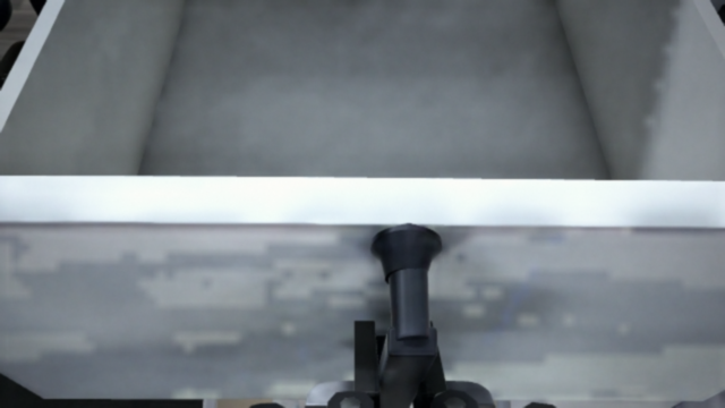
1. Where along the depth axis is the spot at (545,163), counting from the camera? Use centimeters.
About 34.2 cm.
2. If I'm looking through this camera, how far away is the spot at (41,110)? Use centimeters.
About 23.2 cm.
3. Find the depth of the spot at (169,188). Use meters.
About 0.147 m.
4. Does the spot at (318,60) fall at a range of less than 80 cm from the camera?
Yes.
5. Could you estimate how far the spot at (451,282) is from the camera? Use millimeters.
About 168 mm.
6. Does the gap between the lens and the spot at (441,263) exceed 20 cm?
No.
